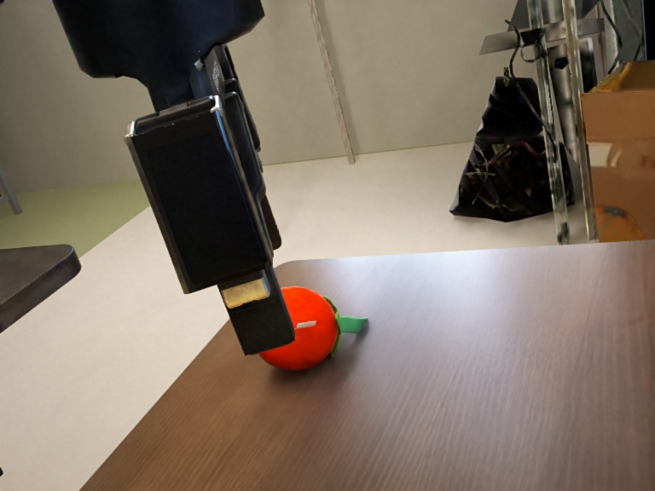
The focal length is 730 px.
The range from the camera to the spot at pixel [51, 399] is 1924 millimetres.
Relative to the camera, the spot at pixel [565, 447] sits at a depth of 332 millimetres.
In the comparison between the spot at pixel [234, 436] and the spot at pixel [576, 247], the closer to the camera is the spot at pixel [234, 436].
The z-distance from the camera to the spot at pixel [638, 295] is 428 millimetres.
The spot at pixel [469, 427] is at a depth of 360 millimetres.
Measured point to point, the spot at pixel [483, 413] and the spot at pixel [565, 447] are 47 millimetres apart.
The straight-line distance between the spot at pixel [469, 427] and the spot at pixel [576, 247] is 193 millimetres.
